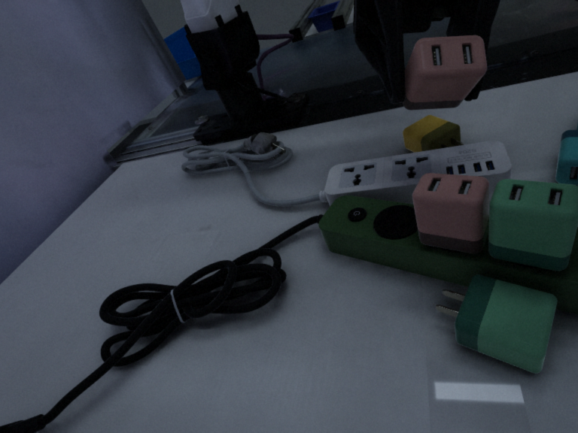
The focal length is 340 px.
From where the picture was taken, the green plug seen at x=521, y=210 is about 16.8 centimetres away.
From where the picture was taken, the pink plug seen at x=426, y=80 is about 19.7 centimetres away.
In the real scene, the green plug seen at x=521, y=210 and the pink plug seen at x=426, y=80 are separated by 9.2 centimetres, point to point.
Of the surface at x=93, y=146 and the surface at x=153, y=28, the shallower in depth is the surface at x=93, y=146.
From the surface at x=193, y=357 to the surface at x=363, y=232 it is 16.5 centimetres.
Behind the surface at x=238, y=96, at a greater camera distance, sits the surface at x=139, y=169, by 8.2 centimetres.
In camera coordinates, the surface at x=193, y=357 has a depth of 27.5 centimetres.
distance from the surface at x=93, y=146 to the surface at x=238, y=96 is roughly 29.9 centimetres
